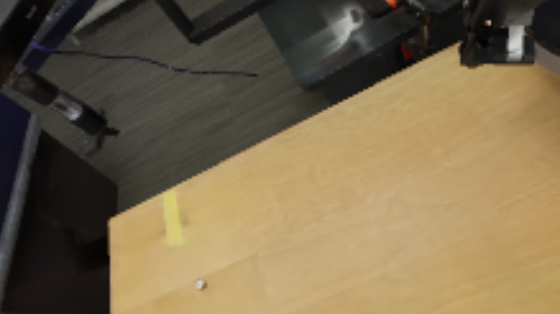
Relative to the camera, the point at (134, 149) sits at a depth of 1731 mm.
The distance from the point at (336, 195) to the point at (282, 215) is 74 mm.
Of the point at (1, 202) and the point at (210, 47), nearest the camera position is the point at (1, 202).
